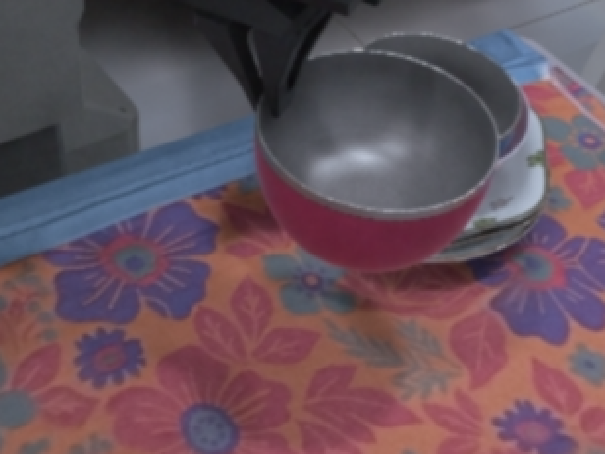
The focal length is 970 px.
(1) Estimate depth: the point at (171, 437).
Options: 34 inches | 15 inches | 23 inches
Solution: 23 inches
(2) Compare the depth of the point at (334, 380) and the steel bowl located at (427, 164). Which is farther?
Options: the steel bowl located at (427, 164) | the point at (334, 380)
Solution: the point at (334, 380)
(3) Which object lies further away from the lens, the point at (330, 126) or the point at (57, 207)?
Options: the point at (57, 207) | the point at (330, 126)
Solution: the point at (57, 207)
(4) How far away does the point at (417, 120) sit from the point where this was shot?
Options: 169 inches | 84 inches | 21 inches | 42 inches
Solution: 21 inches
